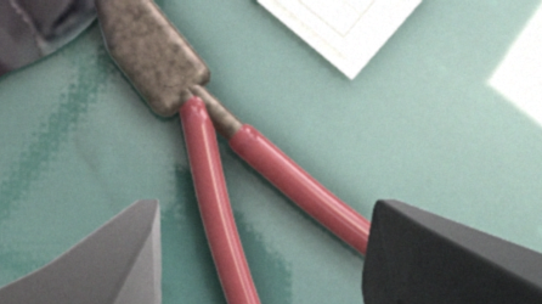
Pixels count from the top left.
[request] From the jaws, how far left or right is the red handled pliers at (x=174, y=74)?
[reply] left: 14 mm
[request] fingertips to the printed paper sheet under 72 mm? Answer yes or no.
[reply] no
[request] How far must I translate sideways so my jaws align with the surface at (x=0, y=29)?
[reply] left: 62 mm
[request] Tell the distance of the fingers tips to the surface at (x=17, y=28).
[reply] 124 mm
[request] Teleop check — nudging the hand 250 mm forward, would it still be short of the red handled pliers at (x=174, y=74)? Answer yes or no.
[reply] no
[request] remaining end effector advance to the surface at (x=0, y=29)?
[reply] 109 mm
